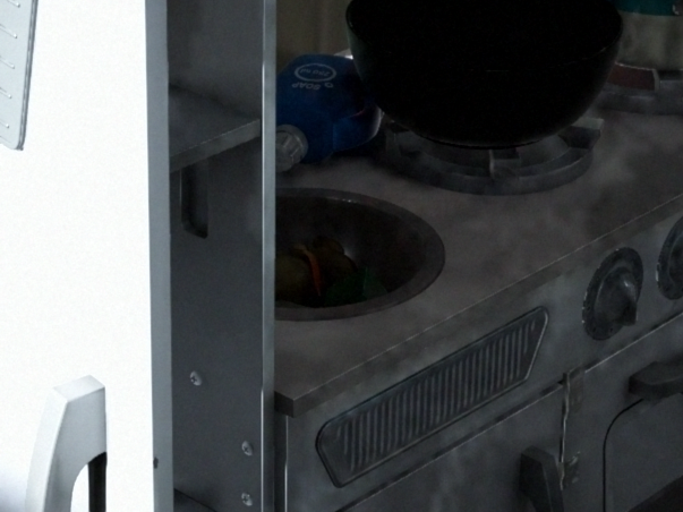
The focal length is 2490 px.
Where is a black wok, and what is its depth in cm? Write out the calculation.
Pixel: (575, 41)
Edges: (353, 58), (615, 58)
Span in pixels = 615 − 353 = 262 px
True span ≈ 15.8 cm
Depth = focal length × true span / span in pixels = 2490 × 15.8 / 262 = 150.2 cm
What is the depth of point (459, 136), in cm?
148.9
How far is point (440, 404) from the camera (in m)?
1.40
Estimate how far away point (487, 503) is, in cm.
147.2
